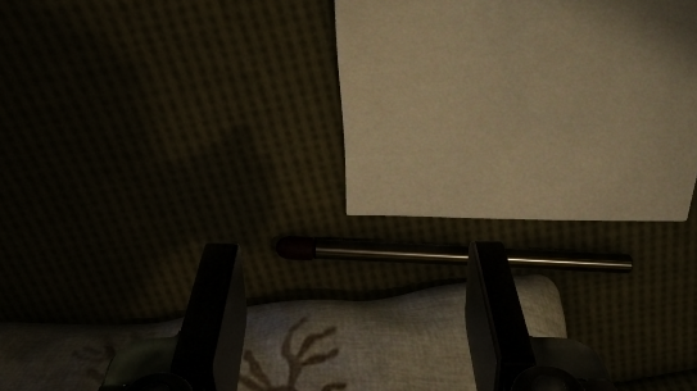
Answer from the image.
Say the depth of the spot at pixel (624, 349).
42.4 centimetres.
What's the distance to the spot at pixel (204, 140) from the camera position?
35.5 centimetres.
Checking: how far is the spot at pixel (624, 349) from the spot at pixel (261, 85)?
24.3 centimetres.
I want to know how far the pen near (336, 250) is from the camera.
37.4 centimetres.
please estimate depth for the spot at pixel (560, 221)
38.1 centimetres.
